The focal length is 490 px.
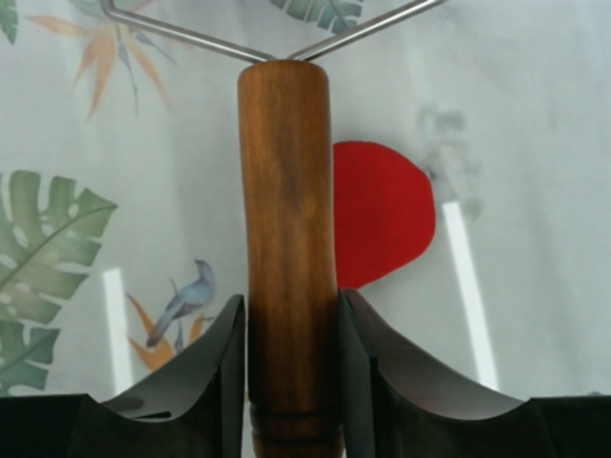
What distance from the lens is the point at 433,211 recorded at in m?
0.213

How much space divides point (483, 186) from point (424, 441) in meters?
0.187

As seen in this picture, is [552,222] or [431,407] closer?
[431,407]

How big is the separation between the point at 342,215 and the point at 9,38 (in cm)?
17.5

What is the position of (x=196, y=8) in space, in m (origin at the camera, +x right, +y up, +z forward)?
(-0.052, 0.105, 0.232)

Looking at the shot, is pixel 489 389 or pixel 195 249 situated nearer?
pixel 489 389

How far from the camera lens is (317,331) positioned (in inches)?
5.14

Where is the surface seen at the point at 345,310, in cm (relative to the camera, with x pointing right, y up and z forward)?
(1.0, -2.1, 12.4)

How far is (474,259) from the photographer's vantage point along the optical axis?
228mm

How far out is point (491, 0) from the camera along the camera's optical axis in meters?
0.238

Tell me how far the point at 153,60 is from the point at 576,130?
0.204 metres

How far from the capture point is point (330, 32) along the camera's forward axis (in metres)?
0.233

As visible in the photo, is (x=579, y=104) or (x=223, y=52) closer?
(x=223, y=52)

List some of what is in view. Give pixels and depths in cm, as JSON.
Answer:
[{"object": "wooden dough roller", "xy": [285, 188], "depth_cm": 13.0}]

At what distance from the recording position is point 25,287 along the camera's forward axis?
21.9cm

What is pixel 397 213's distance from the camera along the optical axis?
0.207 metres

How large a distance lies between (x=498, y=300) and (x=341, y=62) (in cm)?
13.4

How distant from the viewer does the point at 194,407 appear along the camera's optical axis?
2.85 inches
